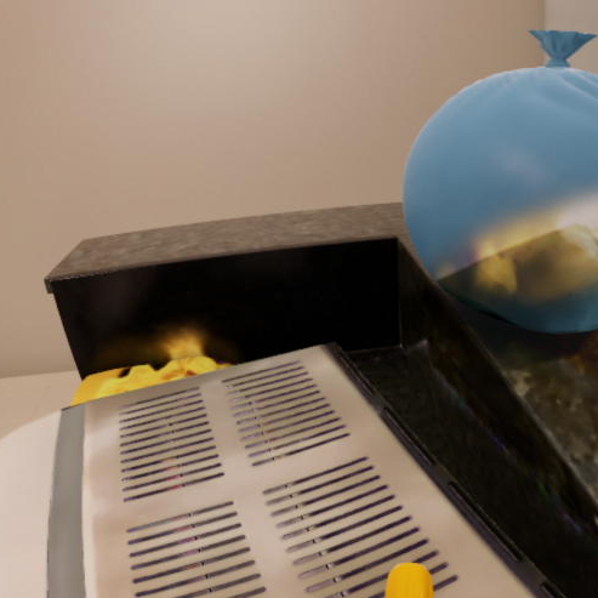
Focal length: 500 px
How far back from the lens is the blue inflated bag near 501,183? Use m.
0.359 m.
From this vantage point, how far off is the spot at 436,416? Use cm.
65.0 cm.
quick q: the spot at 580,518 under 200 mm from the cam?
No.
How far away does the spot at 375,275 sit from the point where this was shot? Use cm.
77.9 cm.
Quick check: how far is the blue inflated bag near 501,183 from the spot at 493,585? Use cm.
29.6 cm.
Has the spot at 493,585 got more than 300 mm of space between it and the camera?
No.
